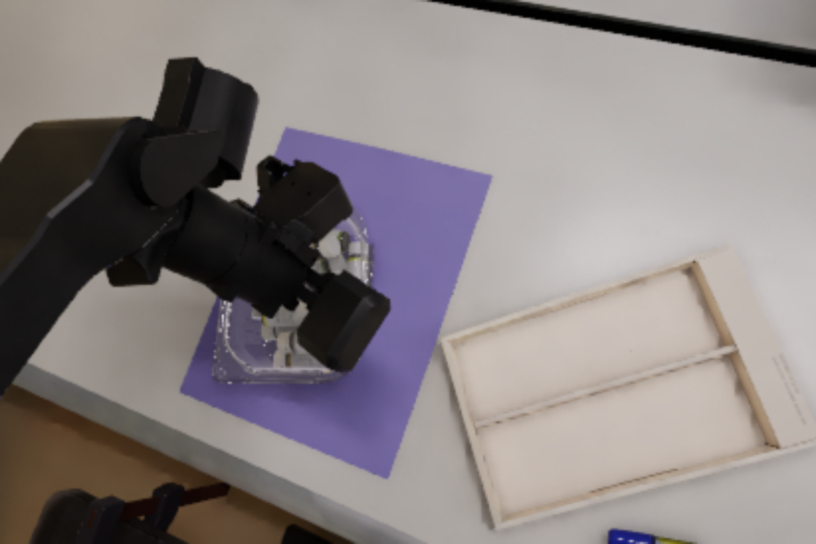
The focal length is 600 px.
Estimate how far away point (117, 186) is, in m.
0.284
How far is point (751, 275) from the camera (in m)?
0.560
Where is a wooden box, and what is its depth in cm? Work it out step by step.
Location: (670, 370)
Edge pixels: (467, 434), (778, 343)
Span in the image = √((778 − 467)² + (434 − 343)²) = 324 px
Real span ≈ 28.7 cm
Depth = focal length × real span ÷ span in the image = 600 × 28.7 ÷ 324 = 53.1 cm
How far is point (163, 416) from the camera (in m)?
0.657
